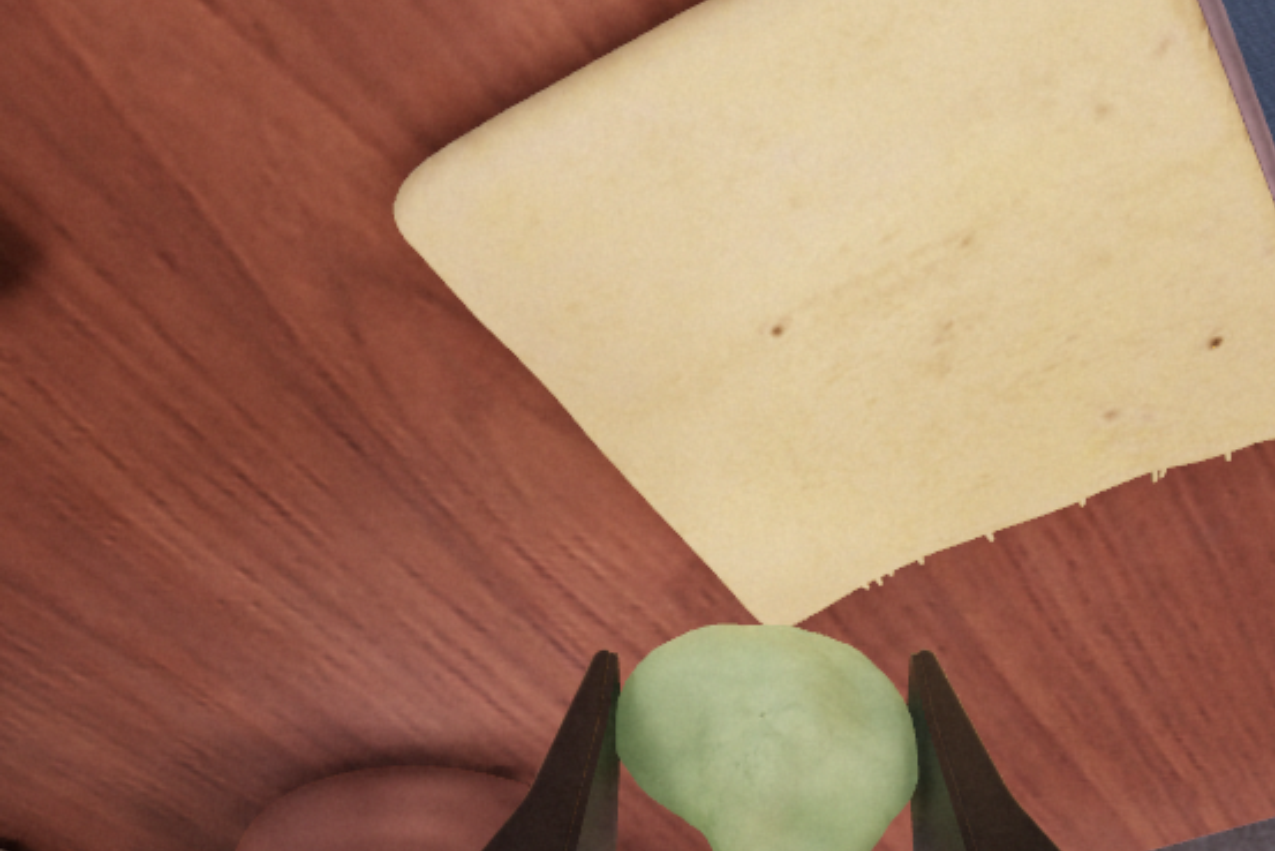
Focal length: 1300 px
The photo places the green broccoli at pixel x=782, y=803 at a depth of 15.1 cm.
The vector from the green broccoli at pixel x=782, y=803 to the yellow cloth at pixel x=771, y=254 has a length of 7.0 cm.
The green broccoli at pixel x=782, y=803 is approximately 3.5 cm in width.
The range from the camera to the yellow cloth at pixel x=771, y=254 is 17.4 cm.
